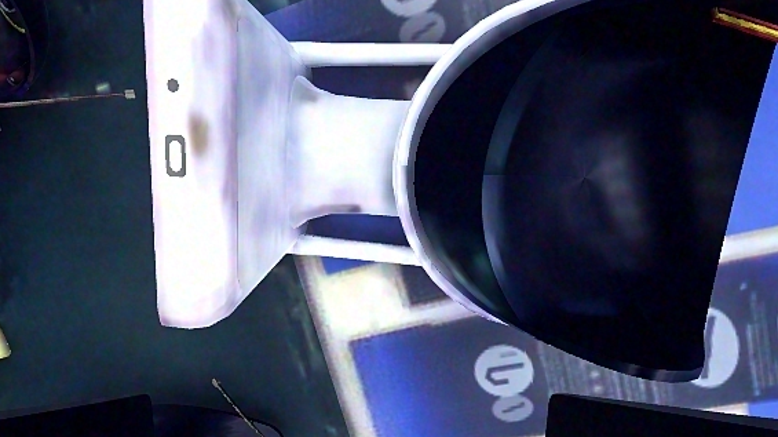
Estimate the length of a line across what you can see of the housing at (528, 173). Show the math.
Actual size: about 16.8 cm
Opposite edges: (151, 168), (739, 177)
Size in the image = sqrt((739 - 151)^2 + (177 - 168)^2) = 588 px
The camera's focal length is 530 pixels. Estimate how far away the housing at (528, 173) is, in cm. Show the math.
Depth = focal length * actual size / size in the image = 530 * 16.8 / 588 = 15.1 cm
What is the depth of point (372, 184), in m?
0.23
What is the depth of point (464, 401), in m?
0.30
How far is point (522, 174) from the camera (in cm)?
16.3
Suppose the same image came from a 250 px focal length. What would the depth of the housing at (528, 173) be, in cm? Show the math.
Depth = focal length * actual size / size in the image = 250 * 16.8 / 588 = 7.1 cm
